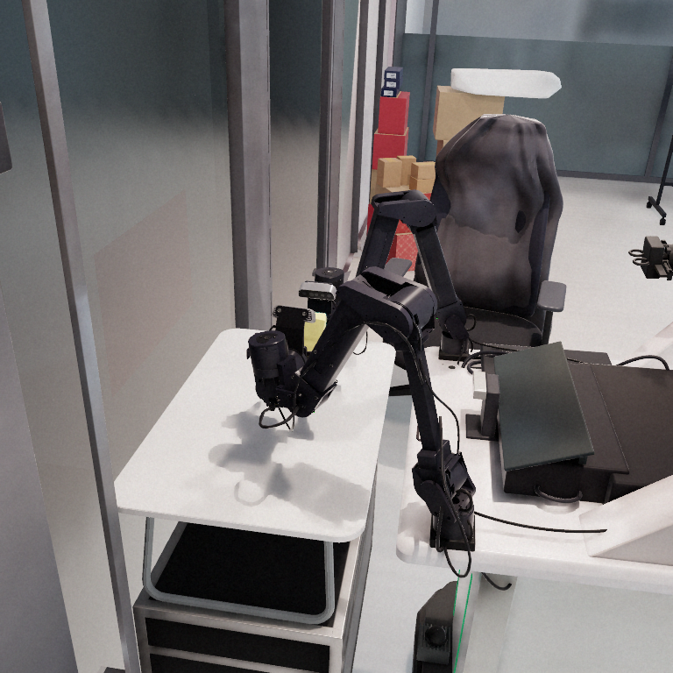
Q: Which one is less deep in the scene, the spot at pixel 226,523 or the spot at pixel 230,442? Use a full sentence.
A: Of the spot at pixel 226,523 and the spot at pixel 230,442, the camera is closer to the spot at pixel 226,523.
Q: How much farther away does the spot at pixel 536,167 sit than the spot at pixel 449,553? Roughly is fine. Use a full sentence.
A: Along the optical axis, the spot at pixel 536,167 lies beyond the spot at pixel 449,553 by 1.3 meters.
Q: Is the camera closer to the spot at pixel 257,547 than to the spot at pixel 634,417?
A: nope
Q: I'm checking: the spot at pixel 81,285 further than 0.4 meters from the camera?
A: yep
